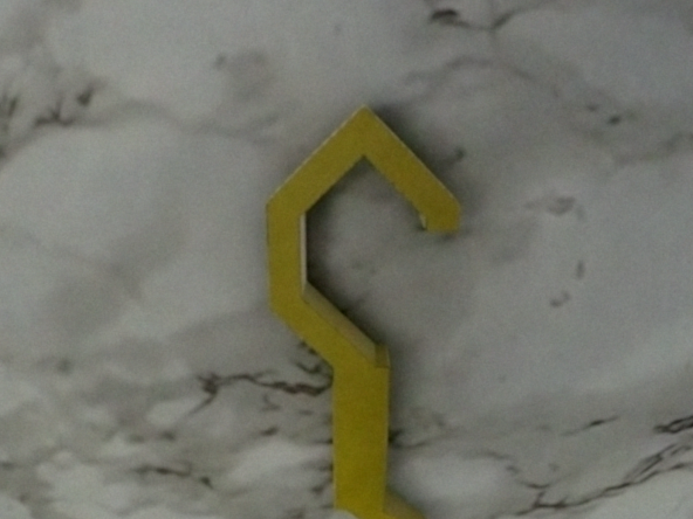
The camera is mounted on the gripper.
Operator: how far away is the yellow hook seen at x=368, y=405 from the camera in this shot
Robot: 11.0 cm
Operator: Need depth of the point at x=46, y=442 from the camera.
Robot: 12.8 cm
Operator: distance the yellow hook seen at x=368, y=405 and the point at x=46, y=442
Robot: 8.6 cm
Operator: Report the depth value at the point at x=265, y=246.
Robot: 11.2 cm
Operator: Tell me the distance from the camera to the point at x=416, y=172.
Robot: 9.7 cm
